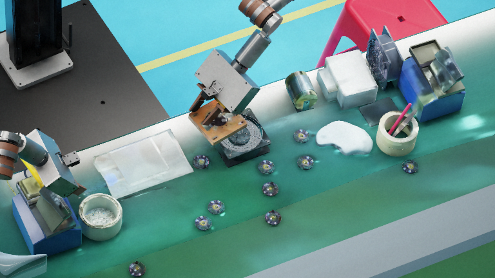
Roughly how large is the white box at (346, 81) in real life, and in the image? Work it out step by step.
Physical span ≈ 14.2 cm
Endpoints: (339, 54), (353, 107)
Span in the image = √((353 - 339)² + (107 - 54)²) = 55 px
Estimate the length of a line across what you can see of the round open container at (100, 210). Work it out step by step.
Physical span ≈ 11.4 cm
Endpoints: (100, 193), (100, 240)
Span in the image = 240 - 193 = 47 px
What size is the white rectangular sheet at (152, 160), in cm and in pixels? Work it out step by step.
Physical span ≈ 20.9 cm
Endpoints: (103, 179), (181, 150)
Span in the image = √((181 - 103)² + (179 - 150)²) = 83 px
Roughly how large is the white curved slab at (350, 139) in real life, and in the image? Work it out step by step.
Physical span ≈ 13.8 cm
Endpoints: (319, 129), (371, 147)
Span in the image = √((371 - 319)² + (147 - 129)²) = 55 px
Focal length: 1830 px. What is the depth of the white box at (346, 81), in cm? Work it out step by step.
Depth = focal length × physical span / span in the image = 1830 × 14.2 / 55 = 472.5 cm
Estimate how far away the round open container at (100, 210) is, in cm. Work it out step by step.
Depth = focal length × physical span / span in the image = 1830 × 11.4 / 47 = 443.9 cm
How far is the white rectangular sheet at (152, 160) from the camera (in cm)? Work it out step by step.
Depth = focal length × physical span / span in the image = 1830 × 20.9 / 83 = 460.8 cm
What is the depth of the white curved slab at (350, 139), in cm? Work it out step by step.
Depth = focal length × physical span / span in the image = 1830 × 13.8 / 55 = 459.2 cm
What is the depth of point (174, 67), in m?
5.493
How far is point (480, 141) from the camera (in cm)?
460.5
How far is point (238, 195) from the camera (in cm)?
445.1
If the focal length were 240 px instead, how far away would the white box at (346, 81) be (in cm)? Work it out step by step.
Depth = focal length × physical span / span in the image = 240 × 14.2 / 55 = 62.0 cm
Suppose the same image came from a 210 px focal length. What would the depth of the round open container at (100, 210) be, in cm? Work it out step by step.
Depth = focal length × physical span / span in the image = 210 × 11.4 / 47 = 50.9 cm
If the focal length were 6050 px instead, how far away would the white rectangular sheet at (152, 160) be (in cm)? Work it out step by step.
Depth = focal length × physical span / span in the image = 6050 × 20.9 / 83 = 1523.4 cm
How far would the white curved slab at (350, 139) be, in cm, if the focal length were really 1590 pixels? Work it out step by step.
Depth = focal length × physical span / span in the image = 1590 × 13.8 / 55 = 398.9 cm
